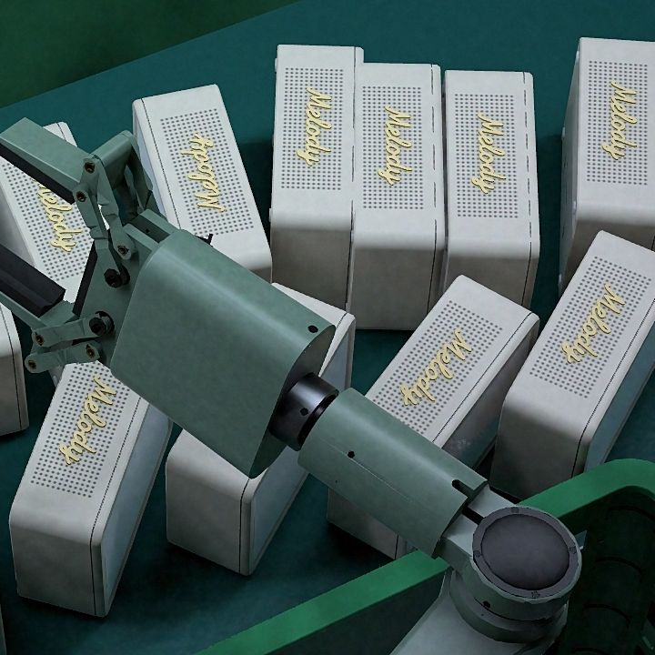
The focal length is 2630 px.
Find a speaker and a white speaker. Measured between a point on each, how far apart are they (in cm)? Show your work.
Speaker: pixel (387, 236), depth ≈ 154.6 cm
White speaker: pixel (115, 465), depth ≈ 146.4 cm
Difference across the image ≈ 20.8 cm
Depth difference = 154.6 − 146.4 = 8.2 cm
Straight-line distance = √(difference across the image² + depth difference²) = √(20.8² + 8.2²) = 22.4 cm
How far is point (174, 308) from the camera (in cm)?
129.7
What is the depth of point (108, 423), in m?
1.479
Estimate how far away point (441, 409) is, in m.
1.475
